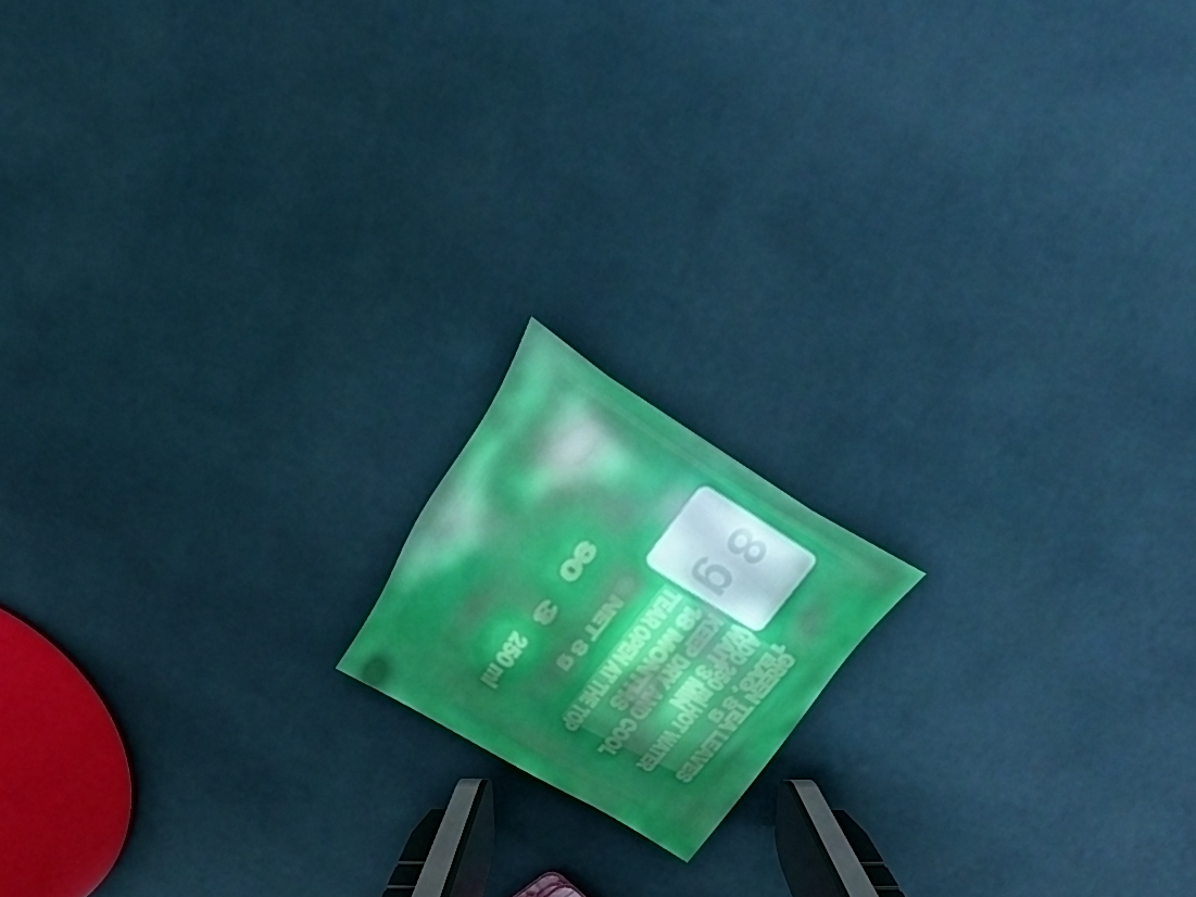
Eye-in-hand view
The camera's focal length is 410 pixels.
distance from camera to the green packet at (675,590)?
=> Around 86 millimeters
the green packet at (675,590) how wide
=> Around 97 millimeters
